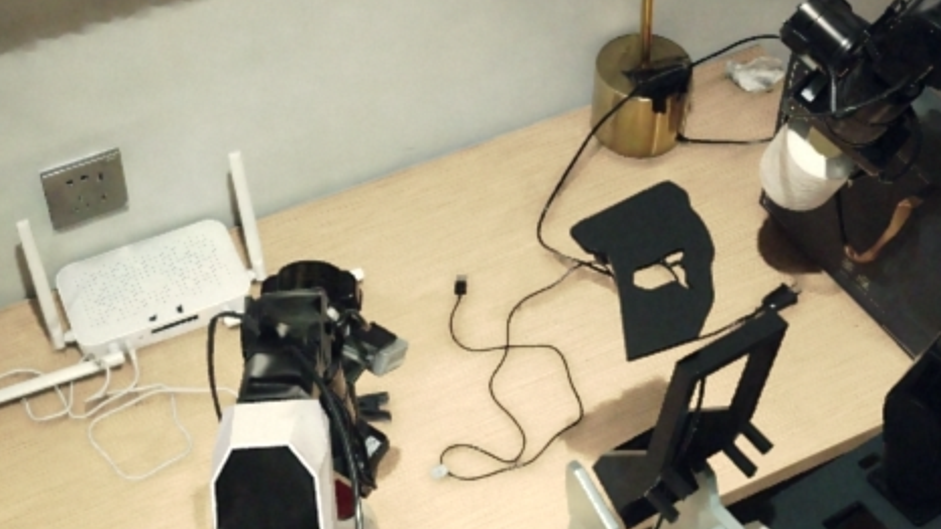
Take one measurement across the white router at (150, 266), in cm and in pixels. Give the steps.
Actual size ~ 24.2 cm
Opposite edges: (40, 303), (256, 231)
Size in pixels = sqrt((256 - 40)**2 + (303 - 231)**2) = 228 px
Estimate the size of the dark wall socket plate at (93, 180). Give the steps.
Actual size ~ 8.6 cm
Opposite edges: (46, 200), (124, 174)
Size in pixels = sqrt((124 - 46)**2 + (200 - 174)**2) = 82 px
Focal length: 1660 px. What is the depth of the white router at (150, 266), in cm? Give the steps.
Distance = focal length * actual size / size in pixels = 1660 * 24.2 / 228 = 176.2 cm
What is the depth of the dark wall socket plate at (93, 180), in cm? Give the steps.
Distance = focal length * actual size / size in pixels = 1660 * 8.6 / 82 = 174.1 cm
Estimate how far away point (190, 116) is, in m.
1.791
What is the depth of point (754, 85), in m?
2.094
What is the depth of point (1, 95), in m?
1.656
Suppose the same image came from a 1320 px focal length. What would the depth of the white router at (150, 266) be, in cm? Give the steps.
Distance = focal length * actual size / size in pixels = 1320 * 24.2 / 228 = 140.1 cm
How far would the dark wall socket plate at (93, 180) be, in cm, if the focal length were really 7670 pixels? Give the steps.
Distance = focal length * actual size / size in pixels = 7670 * 8.6 / 82 = 804.4 cm
